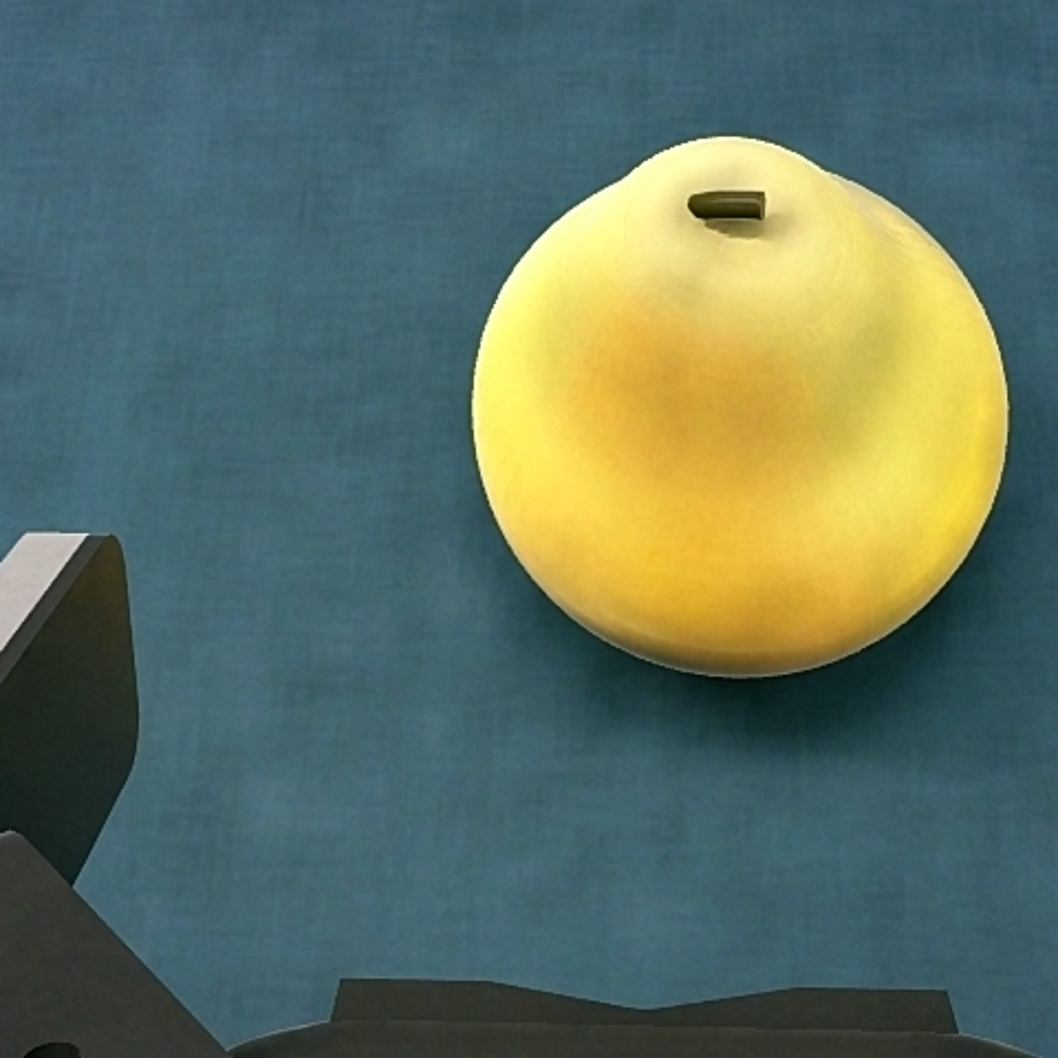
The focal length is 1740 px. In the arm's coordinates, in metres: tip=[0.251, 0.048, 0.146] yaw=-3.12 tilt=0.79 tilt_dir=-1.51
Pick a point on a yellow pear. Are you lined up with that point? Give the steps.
Yellow pear: pixel (759, 402)
Where the gripper would land if lowered vertically: (647, 886)
Error right in the picture ~ 0.015 m
Error up in the picture ~ 0.044 m
Picture right, in the arm's axes = (cos(yaw), sin(yaw)) = (cos(-3.12), sin(-3.12)) = (-1.000, -0.022)
Picture up, in the arm's axes = (-sin(yaw), cos(yaw)) = (0.022, -1.000)
Move = error right * picture right + error up * picture up = 0.015 * (-1.000, -0.022) + 0.044 * (0.022, -1.000) = (-0.014, -0.044) m
Goal = tip + move = (0.251, 0.048) + (-0.014, -0.044) = (0.237, 0.004) m
Length of the move = sqrt((-0.014)**2 + (-0.044)**2) = 0.046 m
Lined up (within 0.02 m)? 0.046 >= 0.02, so no
